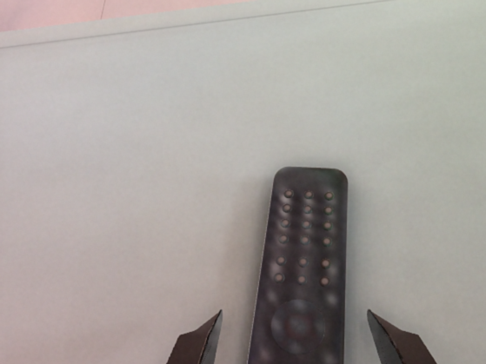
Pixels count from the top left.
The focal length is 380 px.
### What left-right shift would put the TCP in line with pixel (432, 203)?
right 8.8 cm

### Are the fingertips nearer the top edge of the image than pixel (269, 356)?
yes

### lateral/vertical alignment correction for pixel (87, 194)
left 13.9 cm; up 4.0 cm

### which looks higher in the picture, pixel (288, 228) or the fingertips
pixel (288, 228)

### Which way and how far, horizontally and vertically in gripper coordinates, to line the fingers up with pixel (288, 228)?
left 0.2 cm; up 3.1 cm

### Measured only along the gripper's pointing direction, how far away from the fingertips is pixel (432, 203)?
roughly 6.5 cm

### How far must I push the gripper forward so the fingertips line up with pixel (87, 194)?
roughly 9.0 cm

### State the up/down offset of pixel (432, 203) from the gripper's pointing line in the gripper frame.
up 3.9 cm

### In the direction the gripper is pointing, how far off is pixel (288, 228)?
roughly 4.0 cm

